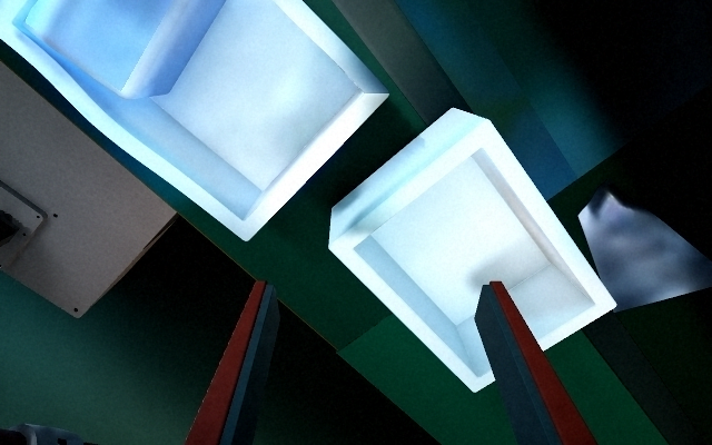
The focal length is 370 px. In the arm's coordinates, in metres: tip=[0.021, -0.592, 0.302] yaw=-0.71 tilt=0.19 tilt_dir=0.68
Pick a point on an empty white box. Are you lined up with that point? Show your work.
Empty white box: pixel (408, 245)
Where the gripper would land: (354, 145)
Gap right in the picture ≈ 0.069 m
Gap up in the picture ≈ -0.124 m
Picture right, in the arm's axes = (cos(yaw), sin(yaw)) = (cos(-0.71), sin(-0.71)) = (0.758, -0.652)
Picture up, in the arm's axes = (-sin(yaw), cos(yaw)) = (0.652, 0.758)
Move = gap right × picture right + gap up × picture up = 0.069 × (0.758, -0.652) + (-0.124) × (0.652, 0.758) = (-0.029, -0.139) m
Target = tip + move = (0.021, -0.592) + (-0.029, -0.139) = (-0.008, -0.731) m
Length of the move = √((-0.029)² + (-0.139)²) = 0.142 m
Lined up (within 0.02 m)? 0.142 ≥ 0.02, so no
